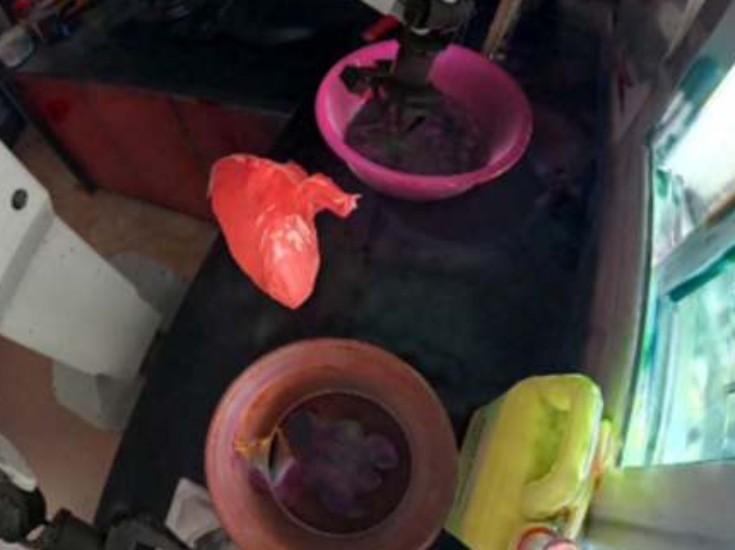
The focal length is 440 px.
1. Relative to the camera, is the red cupboard located at (96, 156) nearer than the spot at (223, 53)? Write 1 for yes and 0 for no.
0
2. Looking at this photo, what's the depth of the spot at (296, 439)? Tell me briefly.
524 mm.
3. Could you estimate how far the red plastic bag located at (284, 248) is from the camera? Tell me briefly.
About 556 mm from the camera.
